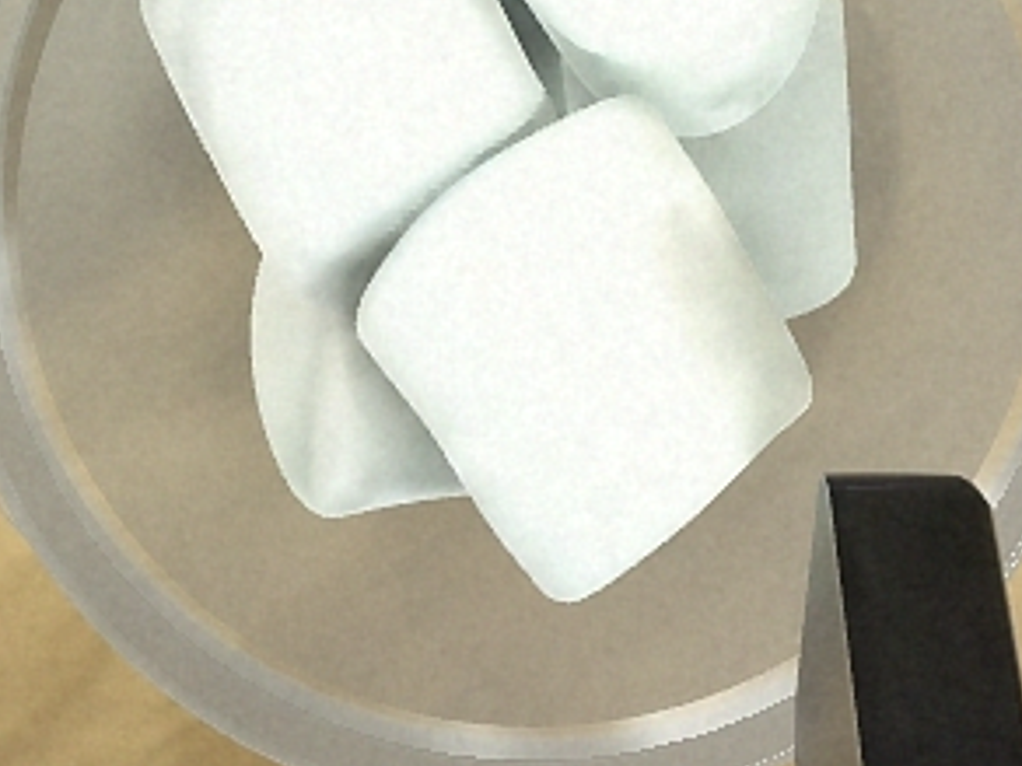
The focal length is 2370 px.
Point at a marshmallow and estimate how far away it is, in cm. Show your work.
Position in the image: (635, 396)
Opposite edges: (472, 171), (705, 507)
Size in the image = sqrt((705 - 472)**2 + (507 - 171)**2) = 409 px
True size ~ 3.2 cm
Depth = focal length * true size / size in the image = 2370 * 3.2 / 409 = 18.5 cm
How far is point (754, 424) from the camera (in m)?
0.183
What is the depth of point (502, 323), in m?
0.183
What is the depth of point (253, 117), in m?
0.188
